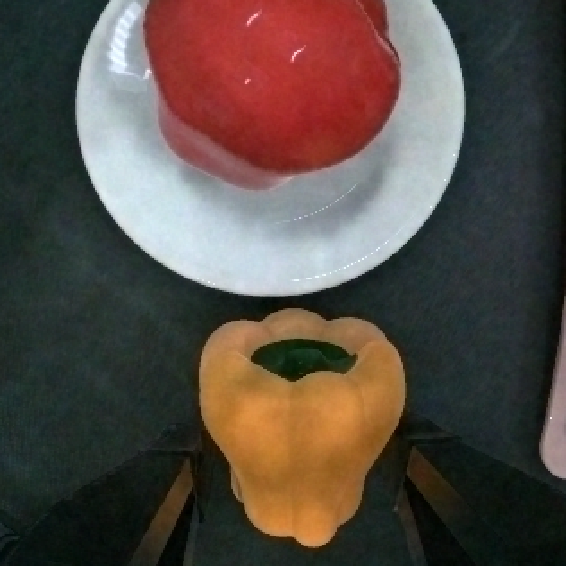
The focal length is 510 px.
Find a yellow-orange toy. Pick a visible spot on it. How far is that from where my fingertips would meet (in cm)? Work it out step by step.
Where the fingertips would meet: pixel (294, 410), depth ≈ 13.8 cm
Yellow-orange toy: pixel (334, 421), depth ≈ 9.8 cm
Ahead = object depth - fingertip depth = 9.8 - 13.8 = -4.0 cm
Right of the fingertips ≈ 0.6 cm
Down from the fingertips ≈ -0.6 cm
Straight-line distance = sqrt(ahead^2 + right^2 + down^2) = sqrt((-4.0)^2 + 0.6^2 + (-0.6)^2) = 4.1 cm
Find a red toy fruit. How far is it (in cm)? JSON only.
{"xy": [280, 45], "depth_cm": 7.6}
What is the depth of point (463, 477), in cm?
9.0
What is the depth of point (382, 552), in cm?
16.9
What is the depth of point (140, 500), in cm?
8.6
